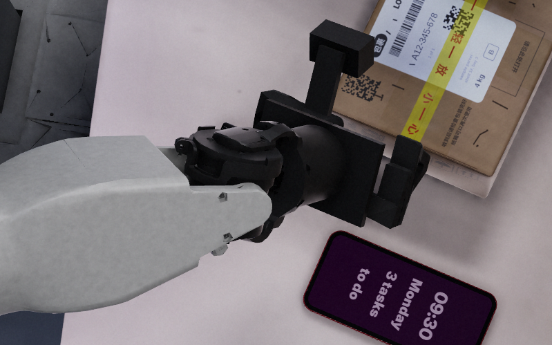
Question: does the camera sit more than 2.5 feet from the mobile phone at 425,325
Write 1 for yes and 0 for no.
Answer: 1

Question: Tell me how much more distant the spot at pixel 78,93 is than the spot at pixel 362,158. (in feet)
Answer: ~2.6 feet

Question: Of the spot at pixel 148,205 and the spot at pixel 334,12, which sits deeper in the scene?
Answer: the spot at pixel 334,12

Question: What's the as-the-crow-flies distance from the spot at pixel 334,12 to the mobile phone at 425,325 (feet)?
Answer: ~1.0 feet

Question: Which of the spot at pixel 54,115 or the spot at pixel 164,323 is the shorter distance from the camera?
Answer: the spot at pixel 164,323

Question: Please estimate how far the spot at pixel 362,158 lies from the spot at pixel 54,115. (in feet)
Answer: ~2.8 feet

